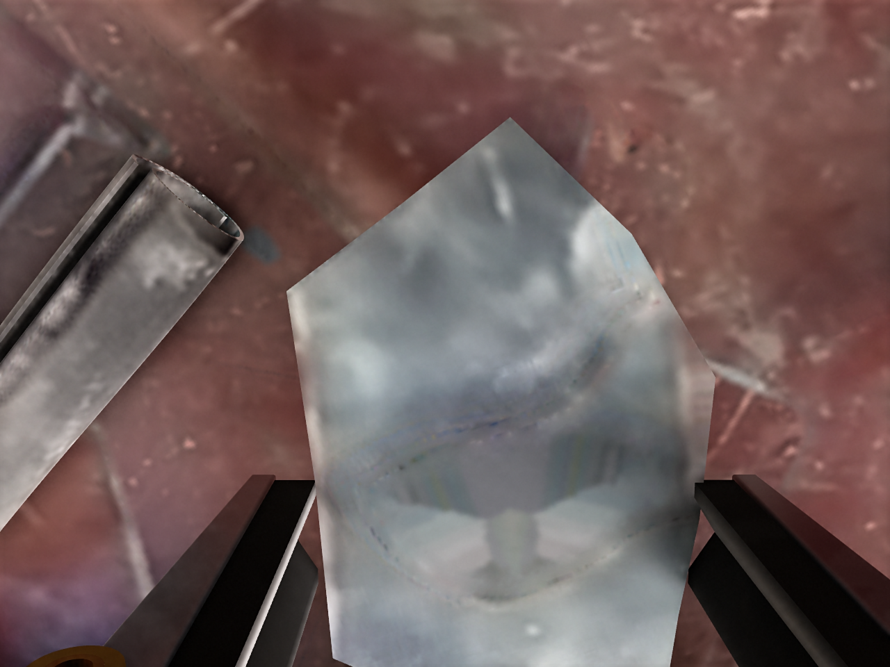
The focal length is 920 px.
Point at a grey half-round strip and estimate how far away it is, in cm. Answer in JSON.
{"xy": [122, 306], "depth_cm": 18.3}
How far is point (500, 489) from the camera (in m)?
0.167
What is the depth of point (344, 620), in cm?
17.1
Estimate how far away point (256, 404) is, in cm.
21.3
